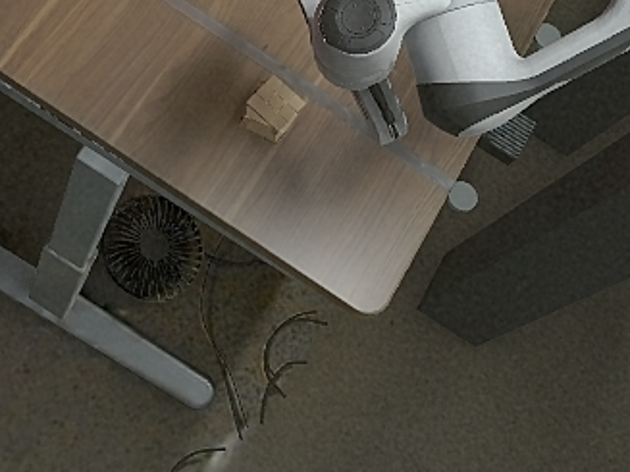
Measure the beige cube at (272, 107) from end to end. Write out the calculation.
Physical size: about 7.5 cm
Edge pixels: (254, 134), (287, 86)
Size in the image = sqrt((287 - 254)^2 + (134 - 86)^2) = 58 px
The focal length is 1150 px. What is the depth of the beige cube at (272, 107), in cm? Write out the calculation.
Distance = focal length * physical size / size in the image = 1150 * 7.5 / 58 = 148.7 cm
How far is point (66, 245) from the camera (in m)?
1.80
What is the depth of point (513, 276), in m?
2.02
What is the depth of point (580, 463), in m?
2.29
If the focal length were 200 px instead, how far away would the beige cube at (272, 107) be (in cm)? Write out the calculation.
Distance = focal length * physical size / size in the image = 200 * 7.5 / 58 = 25.9 cm
